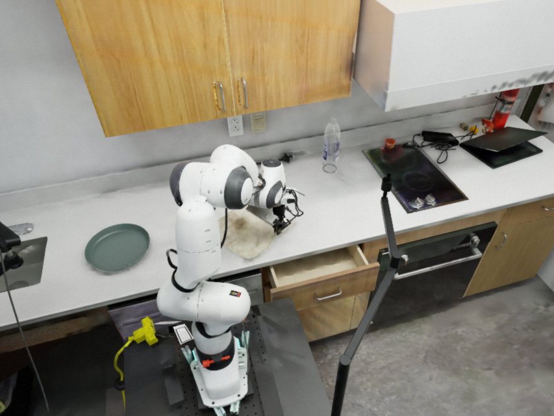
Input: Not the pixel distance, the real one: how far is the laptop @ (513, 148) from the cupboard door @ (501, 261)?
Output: ~0.6 m.
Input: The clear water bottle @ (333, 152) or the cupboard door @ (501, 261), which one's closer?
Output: The clear water bottle.
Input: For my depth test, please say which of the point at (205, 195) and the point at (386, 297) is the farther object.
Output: The point at (386, 297).
